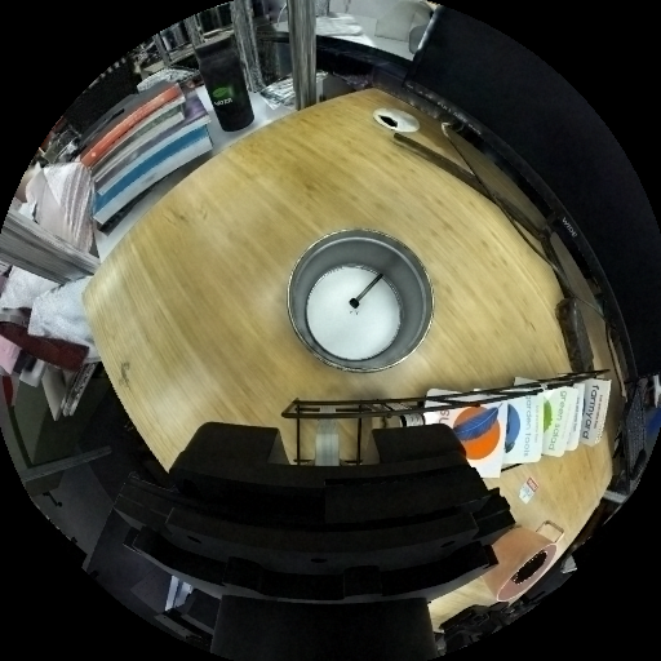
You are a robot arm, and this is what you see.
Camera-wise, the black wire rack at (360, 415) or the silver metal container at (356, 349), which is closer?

The black wire rack.

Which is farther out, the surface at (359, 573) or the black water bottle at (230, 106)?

The black water bottle at (230, 106).

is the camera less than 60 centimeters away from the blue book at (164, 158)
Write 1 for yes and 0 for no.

1

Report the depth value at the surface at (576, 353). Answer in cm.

23.6 centimeters.

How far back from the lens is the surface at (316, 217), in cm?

27.3 centimeters.

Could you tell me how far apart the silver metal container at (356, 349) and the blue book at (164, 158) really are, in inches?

18.0 inches.

